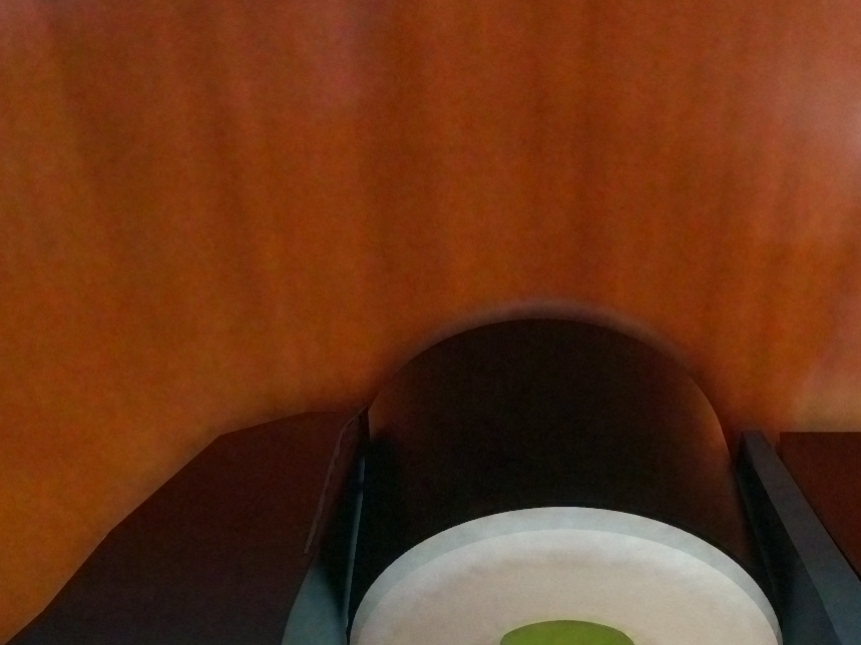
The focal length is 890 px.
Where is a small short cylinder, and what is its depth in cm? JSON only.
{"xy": [582, 529], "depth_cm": 6.1}
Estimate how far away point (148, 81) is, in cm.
7.2
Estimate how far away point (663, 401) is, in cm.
7.5
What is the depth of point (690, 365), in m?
0.086
